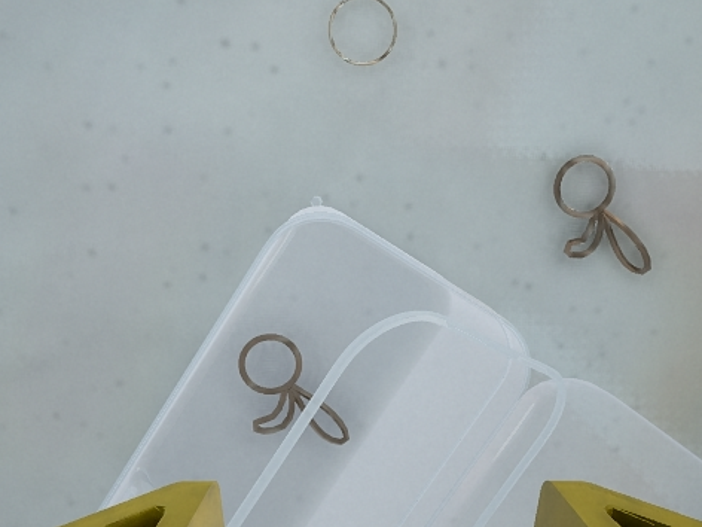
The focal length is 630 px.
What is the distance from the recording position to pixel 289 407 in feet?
0.663

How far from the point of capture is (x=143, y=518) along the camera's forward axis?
0.073 m

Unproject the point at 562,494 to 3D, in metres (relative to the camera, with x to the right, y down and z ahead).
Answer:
(0.025, 0.028, 0.077)

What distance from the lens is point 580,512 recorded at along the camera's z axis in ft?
0.239

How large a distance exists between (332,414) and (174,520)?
13.4 centimetres

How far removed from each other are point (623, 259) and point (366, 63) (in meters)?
0.104

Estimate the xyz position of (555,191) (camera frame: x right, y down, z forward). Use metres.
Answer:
(0.064, -0.023, 0.199)

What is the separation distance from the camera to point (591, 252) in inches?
8.03

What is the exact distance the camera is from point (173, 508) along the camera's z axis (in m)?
0.073

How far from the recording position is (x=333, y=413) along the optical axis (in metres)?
0.203

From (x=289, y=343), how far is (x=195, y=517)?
0.409ft

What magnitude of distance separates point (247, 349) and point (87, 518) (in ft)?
0.412

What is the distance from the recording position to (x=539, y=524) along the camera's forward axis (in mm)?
86

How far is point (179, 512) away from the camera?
7.2 cm

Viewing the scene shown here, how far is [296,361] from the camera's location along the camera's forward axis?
0.652ft

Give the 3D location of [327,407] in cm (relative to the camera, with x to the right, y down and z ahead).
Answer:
(-0.7, 4.6, 20.3)
